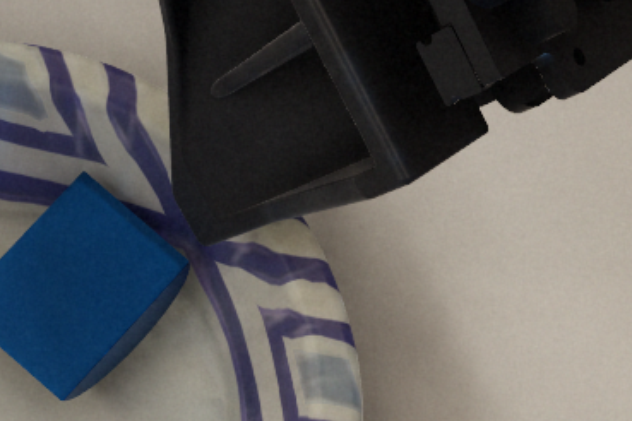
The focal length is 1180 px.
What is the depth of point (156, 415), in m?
0.255
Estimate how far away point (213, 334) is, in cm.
25.5
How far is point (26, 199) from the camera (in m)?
0.256
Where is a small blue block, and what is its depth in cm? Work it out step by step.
Location: (53, 290)
Edges: (15, 360), (141, 219)
Apparent size = √((141 − 15)² + (360 − 219)²) = 189 px
True size ≈ 3.8 cm
Distance = focal length × true size / apparent size = 1180 × 3.8 / 189 = 23.7 cm
